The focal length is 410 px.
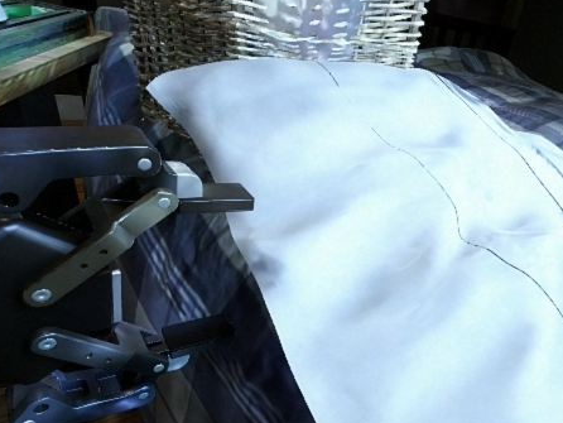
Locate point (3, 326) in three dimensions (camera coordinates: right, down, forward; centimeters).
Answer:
(-10.1, 4.9, 20.5)

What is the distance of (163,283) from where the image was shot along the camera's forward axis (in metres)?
0.567

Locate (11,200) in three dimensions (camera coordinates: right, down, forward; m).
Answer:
(-0.088, -0.001, 0.188)

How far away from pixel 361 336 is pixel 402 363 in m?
0.029

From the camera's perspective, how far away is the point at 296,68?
0.423 metres

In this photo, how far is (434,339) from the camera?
0.644 ft

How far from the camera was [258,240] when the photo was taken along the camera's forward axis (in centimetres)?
27.2

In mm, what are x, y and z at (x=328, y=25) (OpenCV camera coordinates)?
(73, -218, 514)

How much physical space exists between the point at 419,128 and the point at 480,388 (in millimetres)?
271

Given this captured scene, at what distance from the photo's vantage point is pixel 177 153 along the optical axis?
2.162 ft

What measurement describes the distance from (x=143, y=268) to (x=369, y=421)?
0.480 metres

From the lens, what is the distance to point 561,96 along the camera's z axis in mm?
1194

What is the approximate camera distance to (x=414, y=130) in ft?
1.232

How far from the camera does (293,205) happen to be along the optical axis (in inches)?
12.16

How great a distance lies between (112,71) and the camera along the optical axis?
899mm
